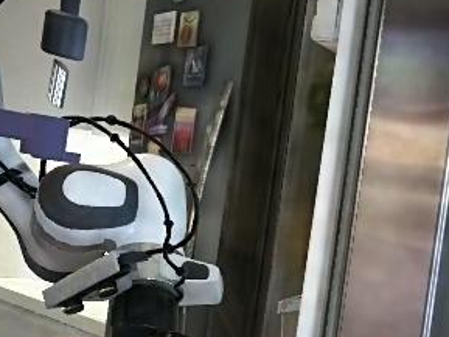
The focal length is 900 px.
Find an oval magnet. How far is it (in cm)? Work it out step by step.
Position in the image: (156, 97)
Edges: (156, 108), (162, 66)
Size in pixels = sqrt((162 - 156)**2 + (108 - 66)**2) = 42 px
Physical size ~ 8.7 cm
Distance = focal length * physical size / size in pixels = 900 * 8.7 / 42 = 186.4 cm
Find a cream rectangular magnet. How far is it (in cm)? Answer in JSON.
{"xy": [187, 30], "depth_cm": 179.2}
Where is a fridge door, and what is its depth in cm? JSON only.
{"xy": [368, 314], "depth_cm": 93.6}
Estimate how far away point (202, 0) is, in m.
1.766
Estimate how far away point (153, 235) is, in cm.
103.1
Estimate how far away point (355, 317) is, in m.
0.942
